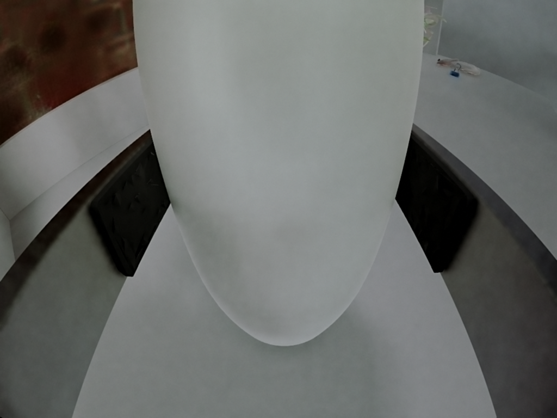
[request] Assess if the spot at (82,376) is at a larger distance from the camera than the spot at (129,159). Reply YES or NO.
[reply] NO
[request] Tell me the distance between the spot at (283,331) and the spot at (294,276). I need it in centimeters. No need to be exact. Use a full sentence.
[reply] The direct distance between the spot at (283,331) and the spot at (294,276) works out to 4 cm.
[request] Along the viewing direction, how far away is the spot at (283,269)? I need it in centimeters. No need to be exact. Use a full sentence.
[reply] The spot at (283,269) has a depth from the camera of 6 cm.
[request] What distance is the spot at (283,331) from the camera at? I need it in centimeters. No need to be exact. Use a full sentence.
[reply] Seen from the camera, the spot at (283,331) lies at a depth of 9 cm.
